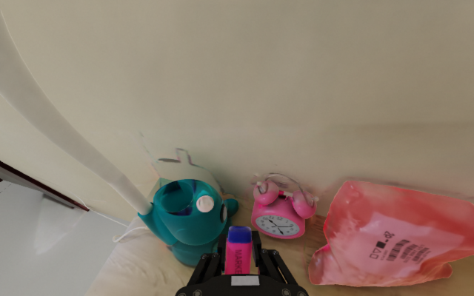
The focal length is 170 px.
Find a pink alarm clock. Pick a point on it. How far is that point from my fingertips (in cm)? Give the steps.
Where the fingertips would meet: at (238, 238), depth: about 18.4 cm
Pink alarm clock: at (289, 217), depth: about 24.3 cm
Ahead = object depth - fingertip depth = 24.3 - 18.4 = 5.9 cm
Right of the fingertips: about 7.3 cm
Down from the fingertips: about 0.0 cm
Total distance = sqrt(ahead^2 + right^2 + down^2) = sqrt(5.9^2 + 7.3^2 + 0.0^2) = 9.4 cm
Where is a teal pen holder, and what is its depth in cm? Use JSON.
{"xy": [187, 213], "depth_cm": 23.3}
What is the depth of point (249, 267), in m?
0.17
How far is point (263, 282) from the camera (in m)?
0.12
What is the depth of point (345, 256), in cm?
24.3
